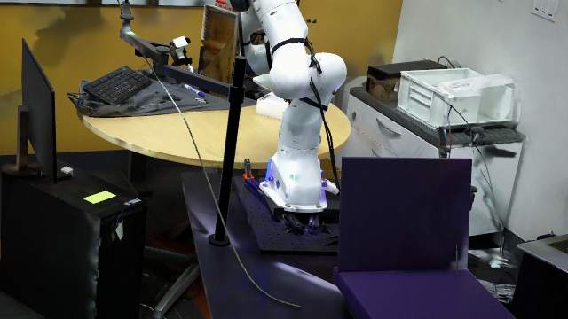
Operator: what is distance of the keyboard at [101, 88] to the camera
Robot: 3.48m
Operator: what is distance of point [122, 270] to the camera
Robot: 3.33m
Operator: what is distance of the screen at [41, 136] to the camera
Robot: 3.19m
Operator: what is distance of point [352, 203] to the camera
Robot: 2.16m
